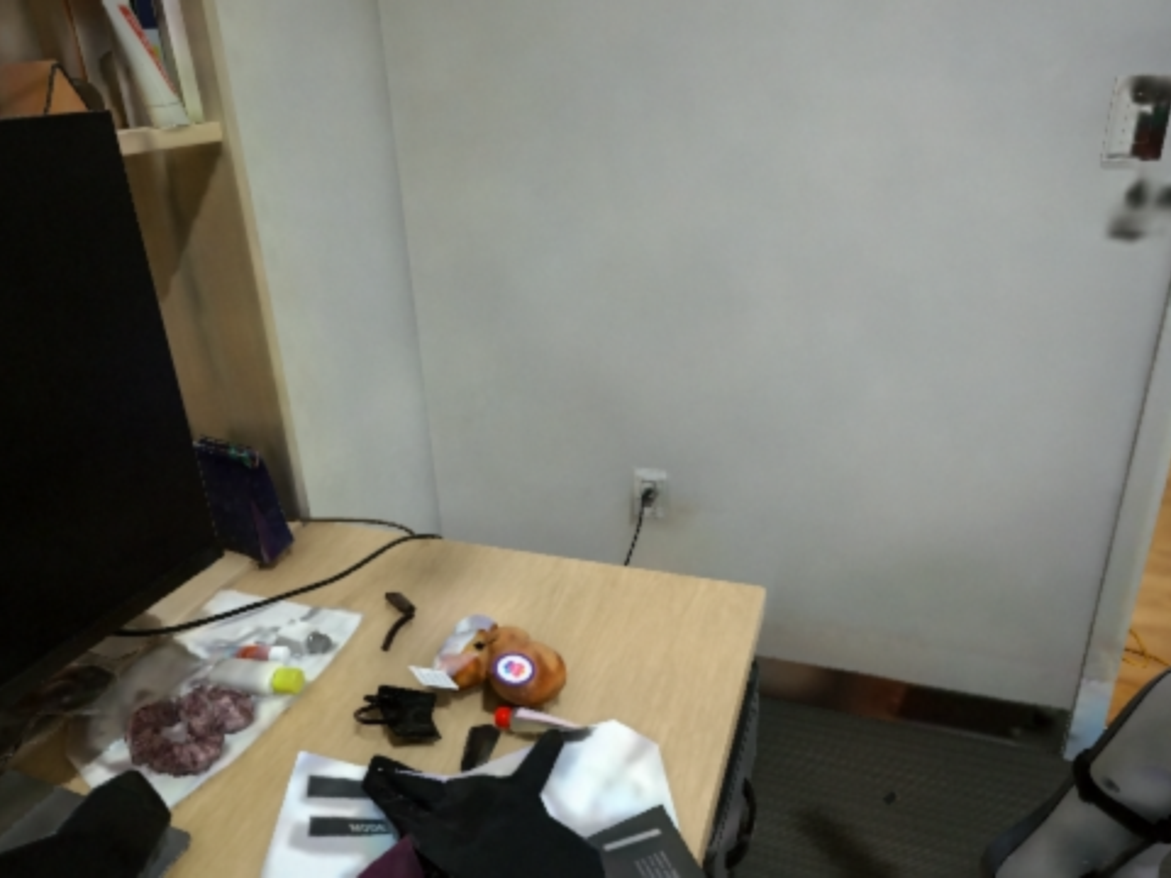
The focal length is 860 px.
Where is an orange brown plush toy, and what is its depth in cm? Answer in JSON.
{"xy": [535, 679], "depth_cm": 72.8}
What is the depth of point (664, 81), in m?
1.437
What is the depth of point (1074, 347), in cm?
135.9
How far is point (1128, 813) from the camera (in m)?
0.508
